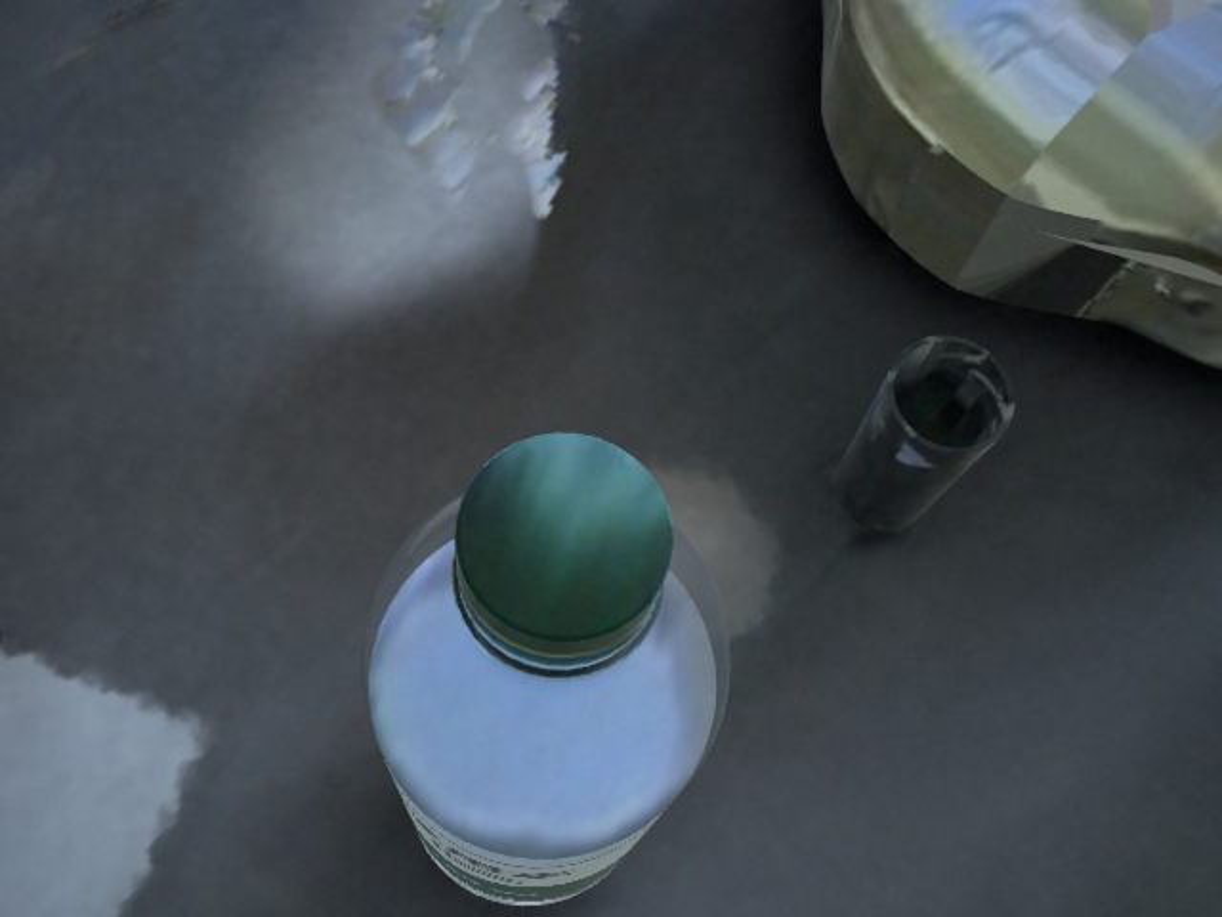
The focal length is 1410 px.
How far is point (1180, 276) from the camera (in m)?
0.43
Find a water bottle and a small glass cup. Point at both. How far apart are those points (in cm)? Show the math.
Water bottle: pixel (589, 784), depth: about 22.4 cm
Small glass cup: pixel (925, 415), depth: about 42.5 cm
Gap in the image plane: about 11.8 cm
Depth gap = 42.5 - 22.4 = 20.1 cm
Total distance = sqrt(gap in the image plane^2 + depth gap^2) = sqrt(11.8^2 + 20.1^2) = 23.3 cm
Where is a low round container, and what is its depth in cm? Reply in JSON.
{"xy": [875, 180], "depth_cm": 45.4}
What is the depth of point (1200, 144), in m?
0.41
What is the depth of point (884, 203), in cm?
45.8
